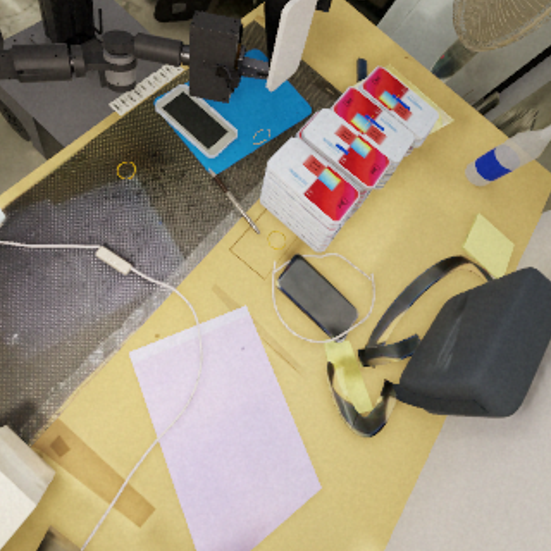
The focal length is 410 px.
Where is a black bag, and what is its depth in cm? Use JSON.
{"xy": [493, 341], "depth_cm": 61.8}
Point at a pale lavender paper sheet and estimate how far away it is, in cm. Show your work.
Position in the image: (217, 450)
Endpoints: (167, 465), (290, 414)
Size in pixels = sqrt((290 - 167)^2 + (465 - 414)^2) = 133 px
Actual size ≈ 21.5 cm
Distance from the camera = focal length * actual size / size in pixels = 410 * 21.5 / 133 = 66.3 cm
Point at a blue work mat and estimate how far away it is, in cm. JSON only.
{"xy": [253, 102], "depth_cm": 90.3}
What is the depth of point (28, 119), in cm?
131.7
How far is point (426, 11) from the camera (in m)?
1.60
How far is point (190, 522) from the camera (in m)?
0.60
